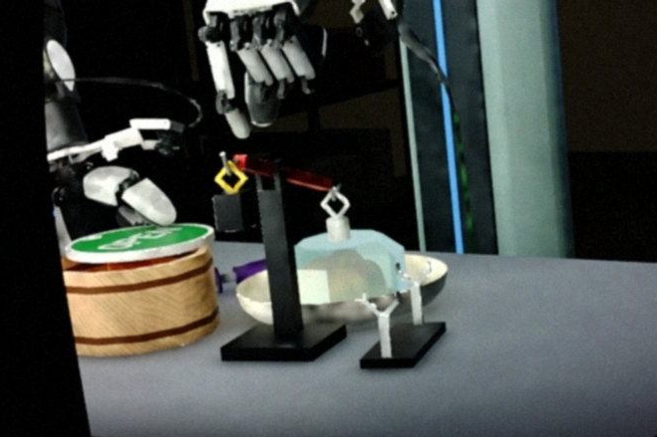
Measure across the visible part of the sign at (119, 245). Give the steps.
Actual span ≈ 13.6 cm
Opposite edges: (65, 252), (214, 234)
Span in the image = sqrt((214 - 65)^2 + (252 - 234)^2) = 150 px
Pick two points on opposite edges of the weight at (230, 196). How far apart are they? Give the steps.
Actual span ≈ 3.2 cm
Opposite edges: (213, 198), (253, 194)
Span in the image = sqrt((253 - 213)^2 + (198 - 194)^2) = 40 px
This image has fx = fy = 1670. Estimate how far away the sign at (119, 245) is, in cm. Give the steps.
Depth = focal length * actual span / span in the image = 1670 * 13.6 / 150 = 151.4 cm
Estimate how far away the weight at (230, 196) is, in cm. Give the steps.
Depth = focal length * actual span / span in the image = 1670 * 3.2 / 40 = 133.6 cm
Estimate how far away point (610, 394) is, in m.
1.201
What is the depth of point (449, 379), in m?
1.283
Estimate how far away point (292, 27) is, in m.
1.409
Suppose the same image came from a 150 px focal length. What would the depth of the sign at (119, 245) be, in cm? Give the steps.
Depth = focal length * actual span / span in the image = 150 * 13.6 / 150 = 13.6 cm
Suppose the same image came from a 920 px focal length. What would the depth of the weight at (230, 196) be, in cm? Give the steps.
Depth = focal length * actual span / span in the image = 920 * 3.2 / 40 = 73.6 cm
